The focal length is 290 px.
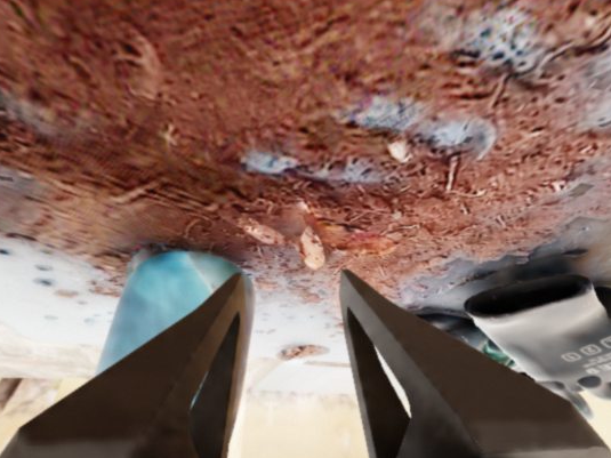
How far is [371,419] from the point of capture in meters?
0.09

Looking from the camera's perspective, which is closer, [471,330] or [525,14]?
[525,14]

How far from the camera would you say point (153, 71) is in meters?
0.09

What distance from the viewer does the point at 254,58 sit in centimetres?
9.2

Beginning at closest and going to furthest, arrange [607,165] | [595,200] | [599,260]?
[607,165]
[595,200]
[599,260]

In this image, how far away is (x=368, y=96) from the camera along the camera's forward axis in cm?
10.4

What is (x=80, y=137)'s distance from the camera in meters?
0.11

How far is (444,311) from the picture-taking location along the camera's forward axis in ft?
0.91

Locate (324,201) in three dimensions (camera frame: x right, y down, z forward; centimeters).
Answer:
(0.9, -1.4, 14.8)

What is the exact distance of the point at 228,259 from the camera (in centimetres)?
19.1

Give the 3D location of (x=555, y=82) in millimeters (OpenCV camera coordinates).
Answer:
(87, -51, 103)

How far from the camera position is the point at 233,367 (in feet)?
0.31

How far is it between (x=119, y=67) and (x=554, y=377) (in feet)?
1.24

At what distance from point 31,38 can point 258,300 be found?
0.20 metres

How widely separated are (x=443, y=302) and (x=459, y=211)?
0.430ft

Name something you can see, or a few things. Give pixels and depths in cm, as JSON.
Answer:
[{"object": "dry leaf", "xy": [315, 260], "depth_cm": 18.9}, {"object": "glove", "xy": [562, 322], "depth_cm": 21.5}]

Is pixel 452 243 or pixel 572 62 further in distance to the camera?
pixel 452 243

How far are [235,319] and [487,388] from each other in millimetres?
77
